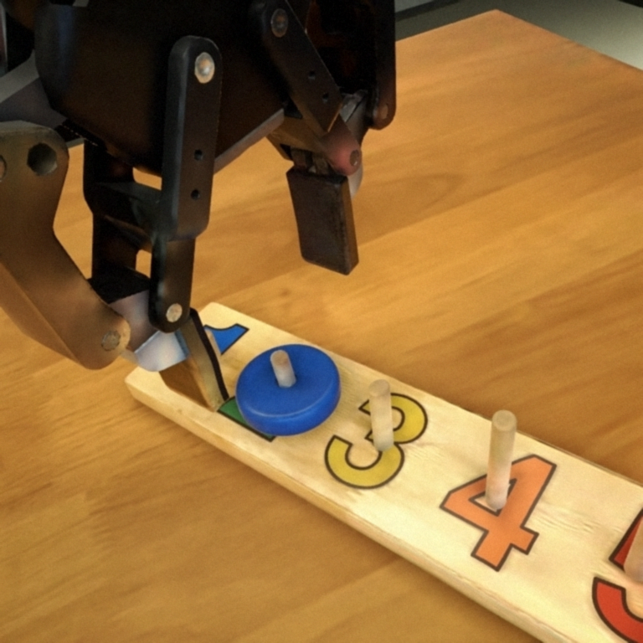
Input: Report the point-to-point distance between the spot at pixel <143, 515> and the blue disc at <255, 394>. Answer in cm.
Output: 5.7
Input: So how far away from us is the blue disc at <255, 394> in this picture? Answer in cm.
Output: 22.9
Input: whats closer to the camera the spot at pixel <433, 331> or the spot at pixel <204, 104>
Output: spot at pixel <204, 104>
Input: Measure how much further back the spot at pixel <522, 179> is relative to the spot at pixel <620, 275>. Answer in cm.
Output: 6.4
